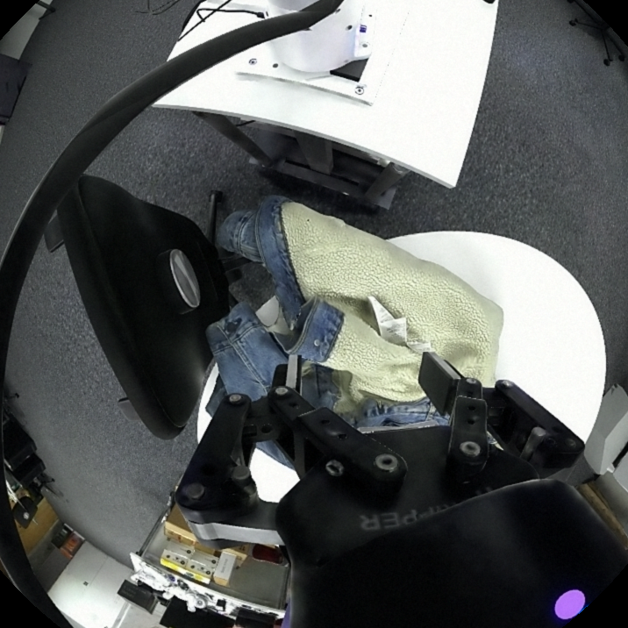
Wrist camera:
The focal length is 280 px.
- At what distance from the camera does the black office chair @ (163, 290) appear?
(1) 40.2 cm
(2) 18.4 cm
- 1
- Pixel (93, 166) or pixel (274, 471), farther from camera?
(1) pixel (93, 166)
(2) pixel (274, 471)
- 1
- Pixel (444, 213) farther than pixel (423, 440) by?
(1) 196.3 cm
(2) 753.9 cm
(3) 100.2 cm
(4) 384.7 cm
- 3
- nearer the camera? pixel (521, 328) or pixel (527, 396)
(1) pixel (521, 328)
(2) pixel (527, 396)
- 2
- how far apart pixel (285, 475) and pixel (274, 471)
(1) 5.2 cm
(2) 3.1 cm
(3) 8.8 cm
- 2
